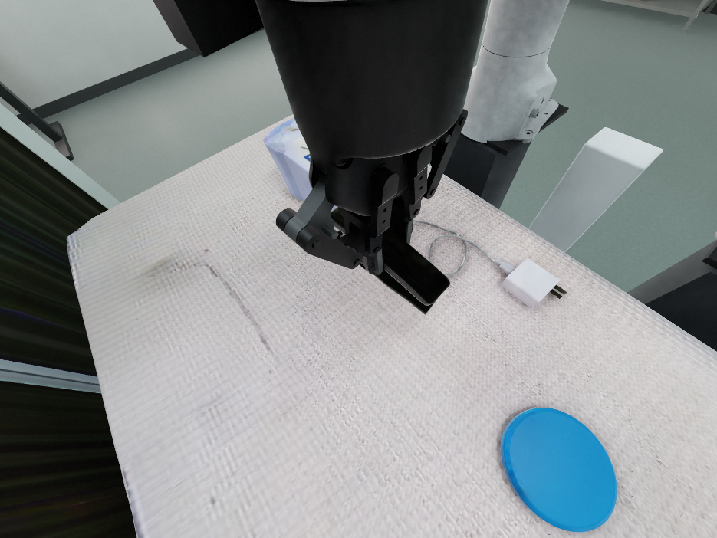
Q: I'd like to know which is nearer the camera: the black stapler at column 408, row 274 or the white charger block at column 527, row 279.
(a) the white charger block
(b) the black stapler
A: b
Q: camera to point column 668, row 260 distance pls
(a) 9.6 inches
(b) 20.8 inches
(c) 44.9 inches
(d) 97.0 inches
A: c
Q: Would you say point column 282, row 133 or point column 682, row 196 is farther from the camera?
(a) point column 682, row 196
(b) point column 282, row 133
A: a
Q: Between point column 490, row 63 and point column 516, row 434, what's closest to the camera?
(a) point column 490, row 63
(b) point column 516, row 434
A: b
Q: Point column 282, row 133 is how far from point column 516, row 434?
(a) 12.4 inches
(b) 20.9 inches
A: b
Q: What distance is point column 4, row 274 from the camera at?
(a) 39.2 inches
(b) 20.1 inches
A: b
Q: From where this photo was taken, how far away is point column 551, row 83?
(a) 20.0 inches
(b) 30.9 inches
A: a
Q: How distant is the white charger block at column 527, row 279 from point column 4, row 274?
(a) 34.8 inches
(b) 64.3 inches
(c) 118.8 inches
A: a
